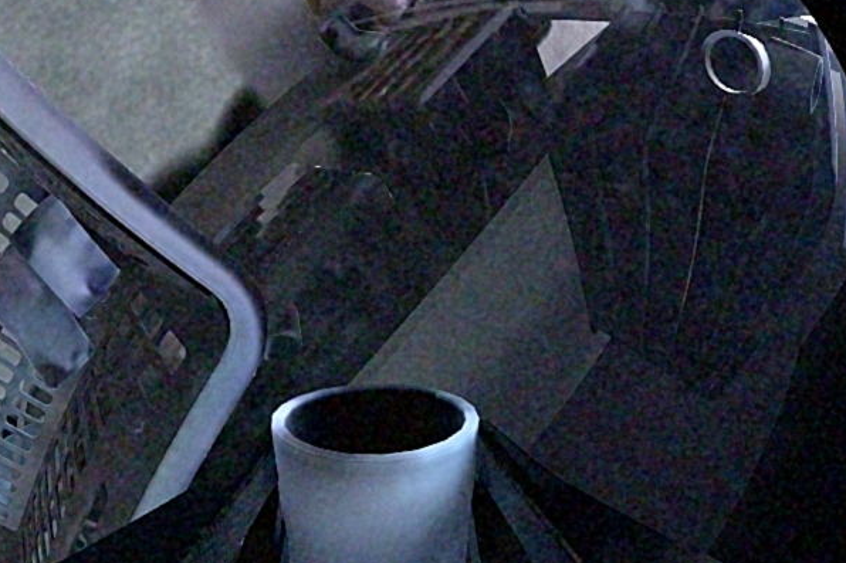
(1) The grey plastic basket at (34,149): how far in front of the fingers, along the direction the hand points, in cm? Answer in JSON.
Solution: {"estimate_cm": 1.5}
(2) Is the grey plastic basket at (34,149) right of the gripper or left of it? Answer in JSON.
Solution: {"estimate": "left"}
